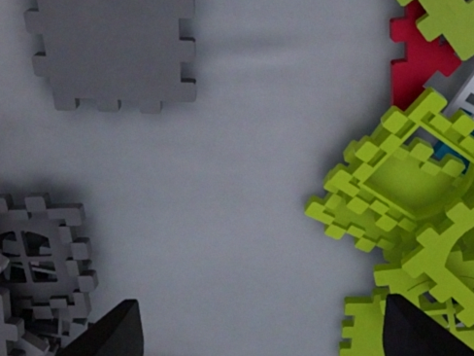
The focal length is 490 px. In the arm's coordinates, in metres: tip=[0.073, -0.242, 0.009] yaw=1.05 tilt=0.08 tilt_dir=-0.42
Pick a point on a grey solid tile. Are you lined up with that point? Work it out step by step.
Grey solid tile: at (129, 17)
Where the gripper would land: (259, 143)
Error right in the picture ≈ -0.040 m
Error up in the picture ≈ 0.049 m
Picture right, in the arm's axes = (cos(yaw), sin(yaw)) = (cos(1.05), sin(1.05)) = (0.498, 0.867)
Picture up, in the arm's axes = (-sin(yaw), cos(yaw)) = (-0.867, 0.498)
Move = error right * picture right + error up * picture up = -0.040 * (0.498, 0.867) + 0.049 * (-0.867, 0.498) = (-0.062, -0.010) m
Target = tip + move = (0.073, -0.242) + (-0.062, -0.010) = (0.011, -0.252) m
Distance to move = sqrt((-0.062)^2 + (-0.010)^2) = 0.063 m
Lined up (within 0.02 m)? 0.063 >= 0.02, so no
